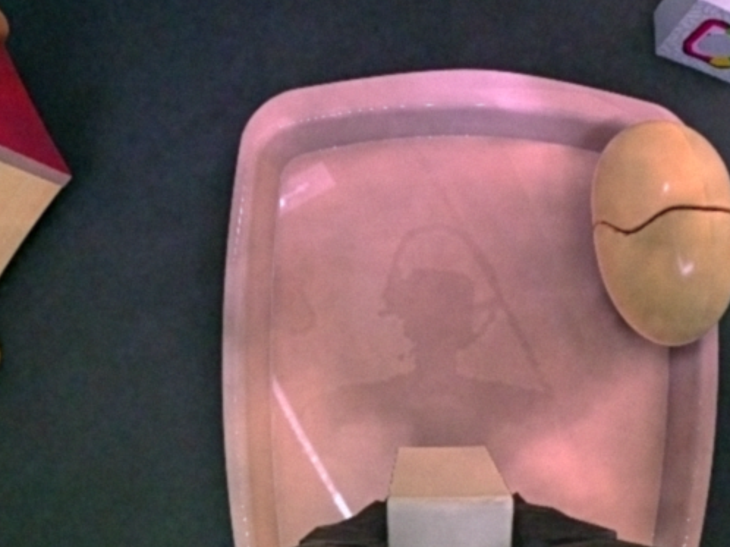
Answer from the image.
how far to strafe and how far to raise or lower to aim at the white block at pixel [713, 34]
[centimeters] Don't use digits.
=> Ten centimetres right; thirteen centimetres up.
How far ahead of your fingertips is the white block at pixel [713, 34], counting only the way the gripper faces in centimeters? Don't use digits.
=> Five centimetres.
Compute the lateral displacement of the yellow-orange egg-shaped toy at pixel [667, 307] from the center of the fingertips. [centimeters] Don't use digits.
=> Six centimetres right.
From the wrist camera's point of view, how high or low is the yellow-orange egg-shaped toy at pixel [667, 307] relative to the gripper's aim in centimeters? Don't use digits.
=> Four centimetres up.
